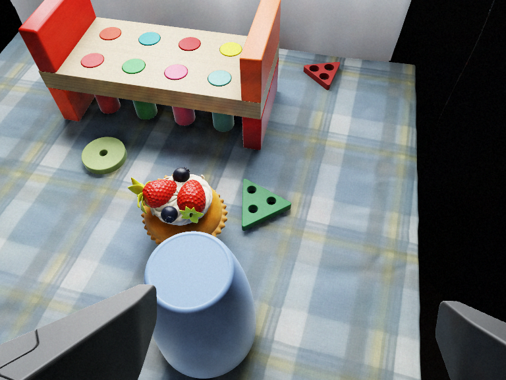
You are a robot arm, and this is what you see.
Counting only the direction the gripper points, the strawberry cupcake at (182, 204) is ahead of the jaw tips by 19.8 cm.
Counting only the direction the gripper points, the red triangle at (318, 76) is ahead of the jaw tips by 40.5 cm.
Counting only the direction the gripper points, the wooden bench at (205, 59) is ahead of the jaw tips by 32.9 cm.
Counting only the direction the gripper points, the green triangle at (258, 202) is ahead of the jaw tips by 27.3 cm.
Counting only the direction the gripper points, pixel (227, 128) is ahead of the jaw tips by 34.0 cm.
Counting only the direction the gripper points, pixel (220, 101) is ahead of the jaw tips by 29.3 cm.
With respect to the gripper tips, the lateral displacement of the strawberry cupcake at (182, 204) is 7.2 cm left.
